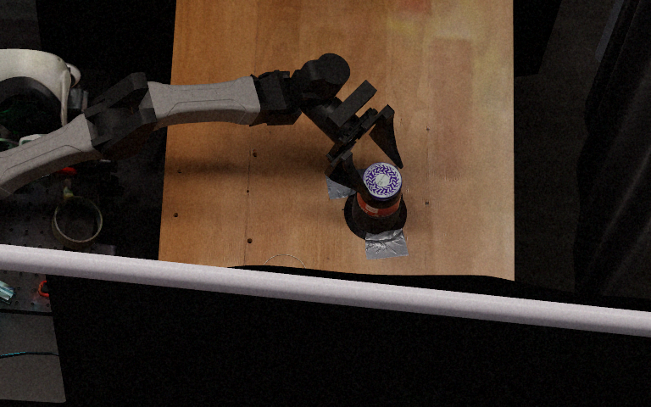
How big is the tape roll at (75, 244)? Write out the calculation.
True size ≈ 8.9 cm
Edge pixels: (68, 247), (85, 197)
Size in the image = √((85 − 68)² + (247 − 197)²) = 53 px
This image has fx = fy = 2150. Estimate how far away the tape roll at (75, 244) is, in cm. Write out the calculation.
Distance = focal length × true size / size in the image = 2150 × 8.9 / 53 = 361.0 cm
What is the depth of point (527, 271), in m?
4.525
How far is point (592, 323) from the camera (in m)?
2.213
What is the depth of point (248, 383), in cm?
259.0
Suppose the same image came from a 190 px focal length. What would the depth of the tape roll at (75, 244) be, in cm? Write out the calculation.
Distance = focal length × true size / size in the image = 190 × 8.9 / 53 = 31.9 cm
